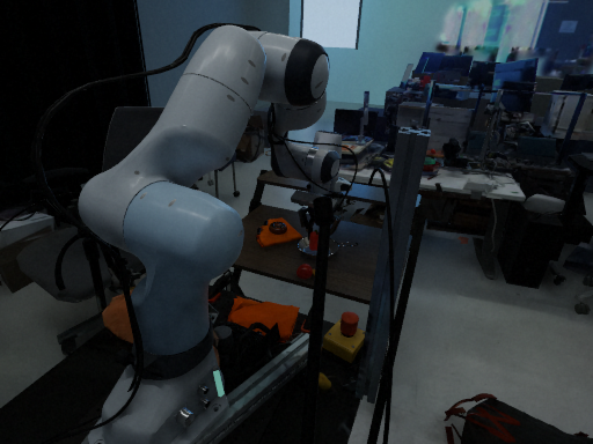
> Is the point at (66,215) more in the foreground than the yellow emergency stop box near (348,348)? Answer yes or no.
Yes.
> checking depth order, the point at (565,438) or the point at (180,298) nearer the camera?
point at (180,298)
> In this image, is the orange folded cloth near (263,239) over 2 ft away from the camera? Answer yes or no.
Yes.
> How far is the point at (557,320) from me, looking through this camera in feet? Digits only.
6.5
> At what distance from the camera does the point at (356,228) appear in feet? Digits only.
4.5
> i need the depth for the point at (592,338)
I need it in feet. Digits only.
6.2
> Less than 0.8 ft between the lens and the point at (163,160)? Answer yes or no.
No.
